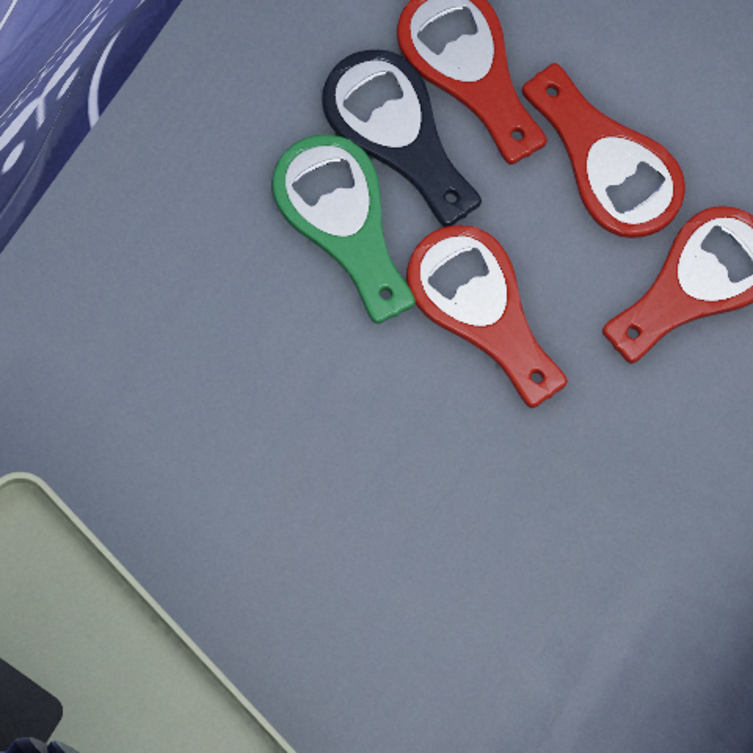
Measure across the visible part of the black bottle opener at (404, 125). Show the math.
Physical size ≈ 7.7 cm
Opposite edges: (335, 65), (459, 172)
Size in pixels = √((459 - 335)² + (172 - 65)²) = 164 px
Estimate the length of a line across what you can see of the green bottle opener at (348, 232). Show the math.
Physical size ≈ 9.5 cm
Opposite edges: (301, 139), (391, 318)
Size in pixels = √((391 - 301)² + (318 - 139)²) = 200 px
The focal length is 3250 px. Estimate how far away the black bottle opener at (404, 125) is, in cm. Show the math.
Distance from the camera = focal length × physical size / size in pixels = 3250 × 7.7 / 164 = 152.6 cm
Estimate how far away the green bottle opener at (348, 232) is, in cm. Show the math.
Distance from the camera = focal length × physical size / size in pixels = 3250 × 9.5 / 200 = 154.4 cm
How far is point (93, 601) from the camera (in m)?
1.237
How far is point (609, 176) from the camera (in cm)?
152.5
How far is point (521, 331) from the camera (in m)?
1.499
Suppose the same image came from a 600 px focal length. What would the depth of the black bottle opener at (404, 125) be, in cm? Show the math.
Distance from the camera = focal length × physical size / size in pixels = 600 × 7.7 / 164 = 28.2 cm
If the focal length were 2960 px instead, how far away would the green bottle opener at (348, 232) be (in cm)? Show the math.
Distance from the camera = focal length × physical size / size in pixels = 2960 × 9.5 / 200 = 140.6 cm
